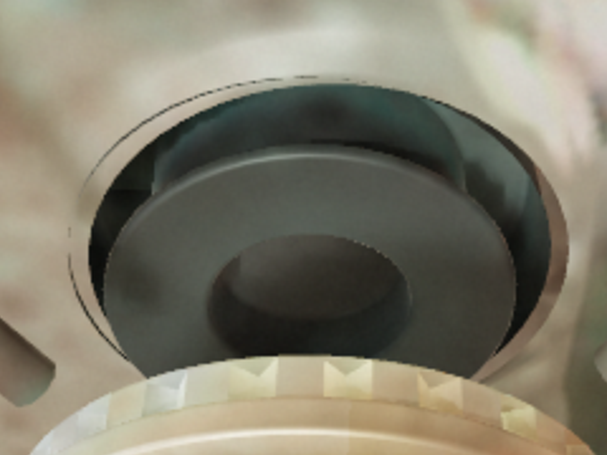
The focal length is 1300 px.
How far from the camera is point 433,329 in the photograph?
163 millimetres

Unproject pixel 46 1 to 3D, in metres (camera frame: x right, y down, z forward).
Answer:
(-0.028, -0.025, 0.142)

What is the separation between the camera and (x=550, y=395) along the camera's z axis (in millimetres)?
189

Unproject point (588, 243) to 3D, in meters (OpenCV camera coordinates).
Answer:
(0.036, 0.002, 0.164)

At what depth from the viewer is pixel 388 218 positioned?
15.0 centimetres

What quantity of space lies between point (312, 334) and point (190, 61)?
4.6 cm

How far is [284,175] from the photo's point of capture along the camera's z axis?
0.145 m

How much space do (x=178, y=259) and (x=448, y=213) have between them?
0.032 metres

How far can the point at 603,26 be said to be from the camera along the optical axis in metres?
0.144

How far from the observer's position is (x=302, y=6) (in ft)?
0.466

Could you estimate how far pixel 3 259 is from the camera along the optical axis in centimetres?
16.9

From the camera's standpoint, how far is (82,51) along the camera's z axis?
146mm

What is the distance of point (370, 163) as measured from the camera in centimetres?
14.4

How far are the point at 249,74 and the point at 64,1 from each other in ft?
0.071

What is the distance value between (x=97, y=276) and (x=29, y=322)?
0.037 feet

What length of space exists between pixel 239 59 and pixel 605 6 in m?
0.041

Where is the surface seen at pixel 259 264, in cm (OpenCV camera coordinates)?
(-0.6, 0.5, 16.9)

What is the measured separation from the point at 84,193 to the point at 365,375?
6.9 cm
